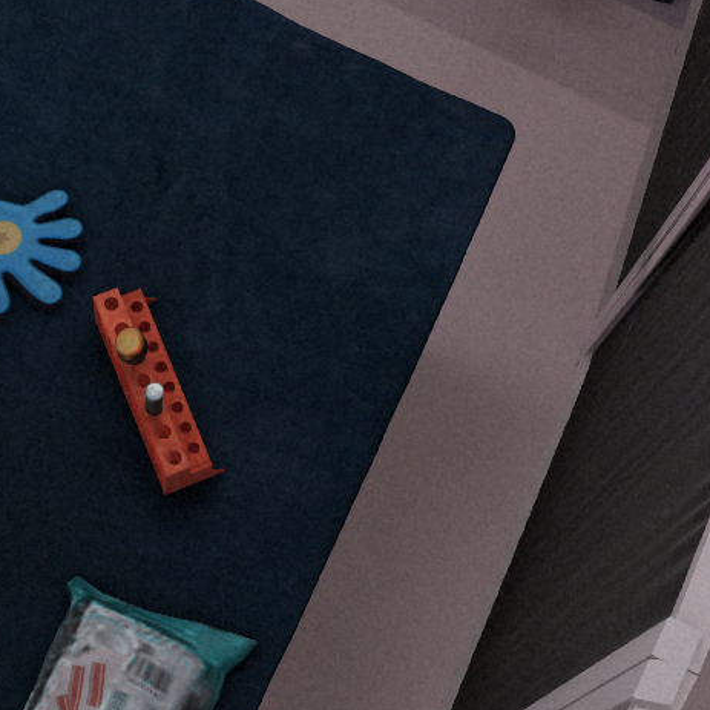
<question>For this image, determine the depth of point x=78, y=402. Report lengths in metres. Roughly is fine.</question>
<answer>2.8 meters</answer>
<question>Check: the orange holder at x=170, y=463 nearer than 1.9 meters to camera? Yes or no?</question>
<answer>No</answer>
<question>What distance separates point x=279, y=373 from the camera (metres)? Roughly is fine.</question>
<answer>2.8 meters</answer>
